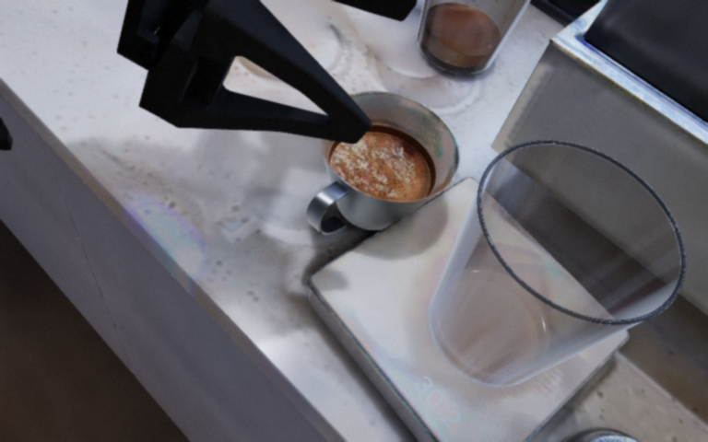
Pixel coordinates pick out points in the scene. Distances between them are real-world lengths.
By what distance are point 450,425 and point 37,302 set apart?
3.645ft

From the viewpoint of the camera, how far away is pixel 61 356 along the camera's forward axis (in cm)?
109.4

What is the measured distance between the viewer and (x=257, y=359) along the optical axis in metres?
0.29

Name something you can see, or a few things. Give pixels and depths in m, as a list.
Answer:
- clear glass (559, 294): 0.275 m
- small steel espresso pitcher (395, 169): 0.317 m

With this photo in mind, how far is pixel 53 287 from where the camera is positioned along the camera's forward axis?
1.16 metres

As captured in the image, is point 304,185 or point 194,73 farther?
point 304,185

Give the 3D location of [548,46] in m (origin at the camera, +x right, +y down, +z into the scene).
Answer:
(0.090, -0.080, 0.268)

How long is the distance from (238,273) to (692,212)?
219 mm

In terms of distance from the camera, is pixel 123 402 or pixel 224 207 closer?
pixel 224 207

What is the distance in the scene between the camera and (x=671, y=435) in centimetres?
29.4

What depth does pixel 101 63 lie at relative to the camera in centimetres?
36.4

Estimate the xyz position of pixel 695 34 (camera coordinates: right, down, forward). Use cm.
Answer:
(14.0, -7.7, 23.9)

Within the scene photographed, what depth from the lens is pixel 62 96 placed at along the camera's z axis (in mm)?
344

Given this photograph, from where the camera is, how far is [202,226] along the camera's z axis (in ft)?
1.02

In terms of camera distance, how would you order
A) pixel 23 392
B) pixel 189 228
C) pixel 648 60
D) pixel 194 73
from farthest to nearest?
pixel 23 392 → pixel 189 228 → pixel 648 60 → pixel 194 73

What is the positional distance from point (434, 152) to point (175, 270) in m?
0.15

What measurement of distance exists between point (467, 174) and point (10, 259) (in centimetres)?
112.5

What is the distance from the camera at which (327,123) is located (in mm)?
237
